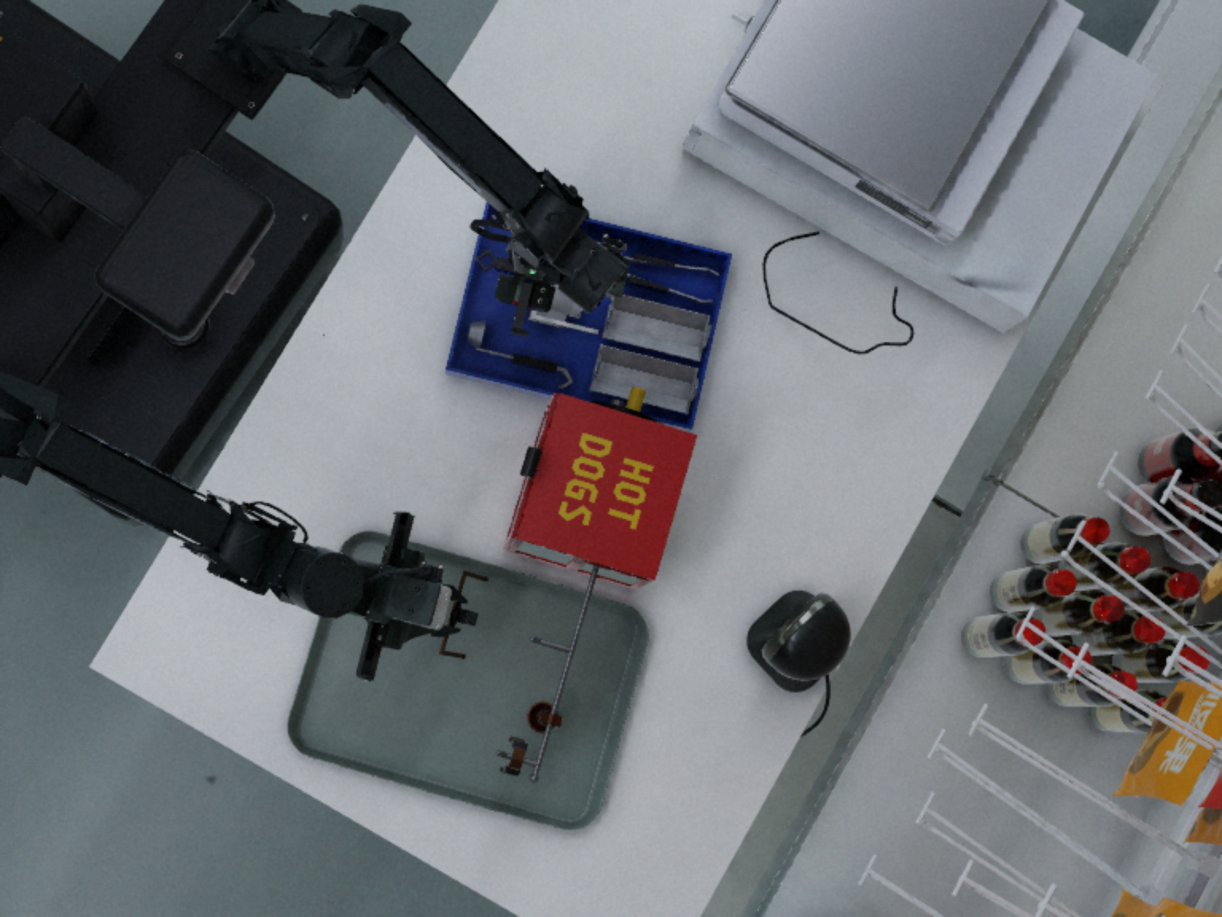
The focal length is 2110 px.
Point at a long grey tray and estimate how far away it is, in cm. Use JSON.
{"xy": [643, 317], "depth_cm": 235.8}
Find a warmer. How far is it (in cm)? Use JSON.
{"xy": [621, 526], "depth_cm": 215.4}
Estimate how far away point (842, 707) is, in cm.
291.3
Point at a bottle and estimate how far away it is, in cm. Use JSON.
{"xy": [1025, 586], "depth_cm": 247.9}
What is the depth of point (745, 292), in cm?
239.2
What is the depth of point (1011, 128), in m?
2.249
